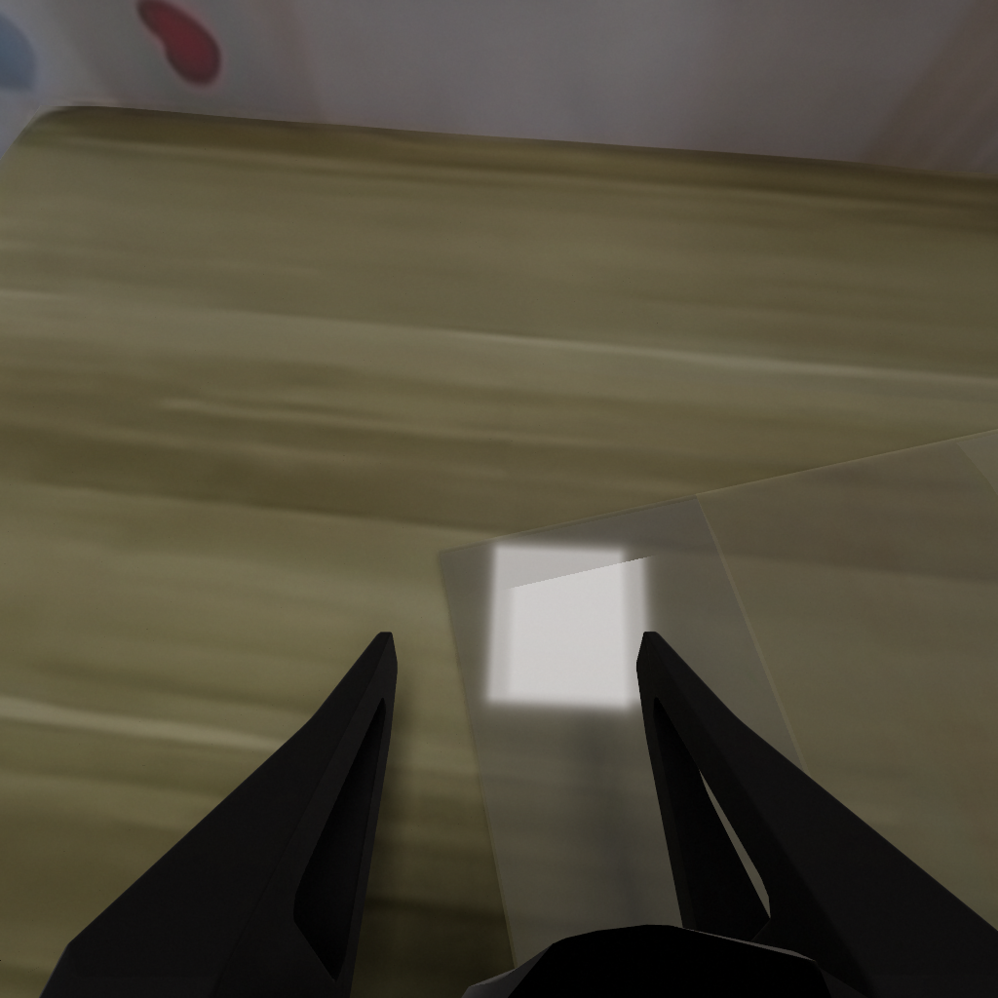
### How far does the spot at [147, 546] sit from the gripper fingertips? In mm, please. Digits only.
149

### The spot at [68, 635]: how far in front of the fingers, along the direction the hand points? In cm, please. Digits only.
3.5

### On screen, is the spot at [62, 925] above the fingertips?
no

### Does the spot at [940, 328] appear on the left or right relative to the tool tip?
right

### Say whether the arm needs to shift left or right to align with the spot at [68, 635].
left

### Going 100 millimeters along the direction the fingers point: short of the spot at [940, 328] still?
yes

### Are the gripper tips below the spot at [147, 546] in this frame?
yes

